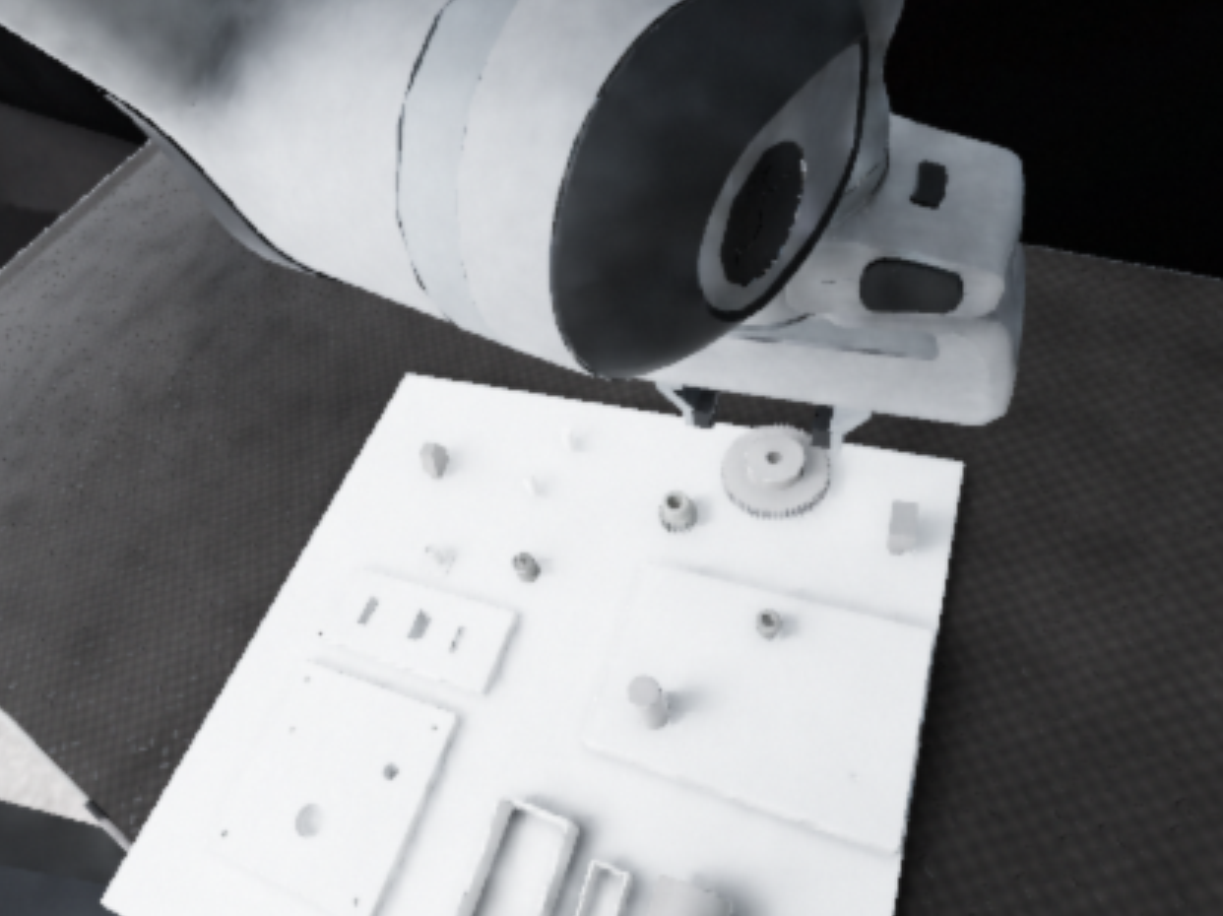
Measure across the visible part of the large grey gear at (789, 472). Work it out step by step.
Real size ~ 6.1 cm
Endpoints: (721, 472), (829, 472)
Apparent size = 829 - 721 = 108 px
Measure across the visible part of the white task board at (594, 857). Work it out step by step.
Real size ~ 38.9 cm
Endpoints: (165, 789), (894, 905)
Apparent size = sqrt((894 - 165)**2 + (905 - 789)**2) = 738 px
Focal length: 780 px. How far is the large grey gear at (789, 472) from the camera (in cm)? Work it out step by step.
Depth = focal length * real size / apparent size = 780 * 6.1 / 108 = 44.1 cm
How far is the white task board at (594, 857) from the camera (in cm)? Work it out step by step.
Depth = focal length * real size / apparent size = 780 * 38.9 / 738 = 41.1 cm
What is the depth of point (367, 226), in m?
0.193
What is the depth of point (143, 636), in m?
0.538
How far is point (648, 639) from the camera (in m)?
0.422
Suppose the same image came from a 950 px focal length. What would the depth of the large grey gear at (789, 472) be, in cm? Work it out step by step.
Depth = focal length * real size / apparent size = 950 * 6.1 / 108 = 53.7 cm
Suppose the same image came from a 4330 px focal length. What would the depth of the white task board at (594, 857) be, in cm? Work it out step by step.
Depth = focal length * real size / apparent size = 4330 * 38.9 / 738 = 228.2 cm
